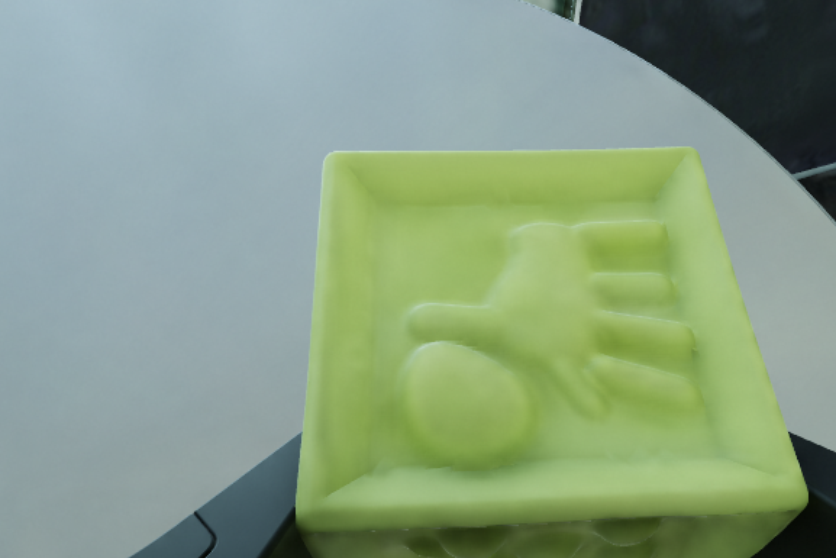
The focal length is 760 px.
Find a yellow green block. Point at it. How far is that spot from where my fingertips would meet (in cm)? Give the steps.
Where the fingertips would meet: pixel (507, 439), depth ≈ 11.4 cm
Yellow green block: pixel (626, 389), depth ≈ 8.9 cm
Ahead = object depth − fingertip depth = 8.9 − 11.4 = -2.5 cm
Right of the fingertips ≈ 1.3 cm
Down from the fingertips ≈ -1.1 cm
Distance = √(ahead² + right² + down²) = √((-2.5)² + 1.3² + (-1.1)²) = 3.0 cm
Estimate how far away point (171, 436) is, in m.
0.37
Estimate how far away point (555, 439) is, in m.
0.09
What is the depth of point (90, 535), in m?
0.35
